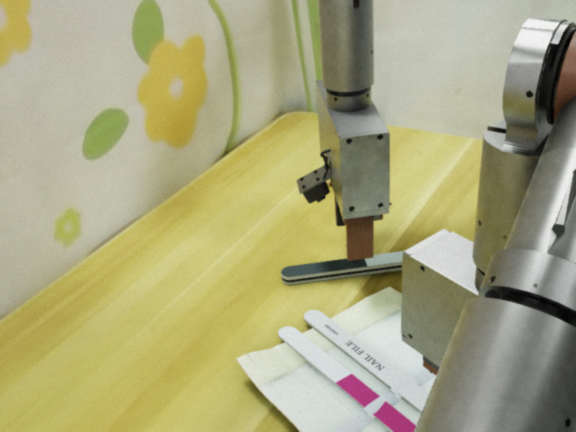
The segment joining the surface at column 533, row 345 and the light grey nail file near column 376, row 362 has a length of 337 mm.
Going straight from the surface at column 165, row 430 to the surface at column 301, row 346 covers 142 mm.
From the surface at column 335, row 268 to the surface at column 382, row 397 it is 181 mm.
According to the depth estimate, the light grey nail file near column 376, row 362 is 570 mm from the camera.
